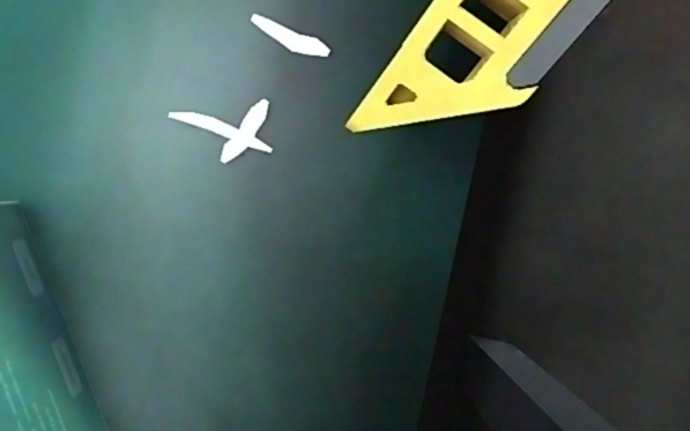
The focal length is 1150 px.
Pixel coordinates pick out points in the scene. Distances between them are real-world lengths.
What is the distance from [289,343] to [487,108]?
9.9cm

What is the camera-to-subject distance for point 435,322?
0.966ft

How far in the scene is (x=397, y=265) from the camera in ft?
0.96

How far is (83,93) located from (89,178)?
0.02 meters

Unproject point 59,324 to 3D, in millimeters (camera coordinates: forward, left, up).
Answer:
(286, 72, -27)

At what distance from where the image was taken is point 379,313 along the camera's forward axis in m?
0.29

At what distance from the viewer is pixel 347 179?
0.29 m

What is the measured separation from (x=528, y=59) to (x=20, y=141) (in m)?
0.14

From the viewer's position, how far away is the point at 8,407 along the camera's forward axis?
226mm

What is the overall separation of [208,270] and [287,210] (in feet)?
0.08

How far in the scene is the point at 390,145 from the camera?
0.963ft

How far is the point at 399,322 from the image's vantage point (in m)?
0.29

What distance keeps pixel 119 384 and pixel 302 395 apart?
4.7 centimetres

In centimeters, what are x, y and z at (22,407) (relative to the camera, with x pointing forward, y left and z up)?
(23.4, 6.6, -3.9)

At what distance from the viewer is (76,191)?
11.50 inches

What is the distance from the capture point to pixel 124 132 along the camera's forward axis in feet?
0.96

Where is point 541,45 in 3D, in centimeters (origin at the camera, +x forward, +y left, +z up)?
(21.5, -3.6, 3.2)

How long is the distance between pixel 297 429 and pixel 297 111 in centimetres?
8.1
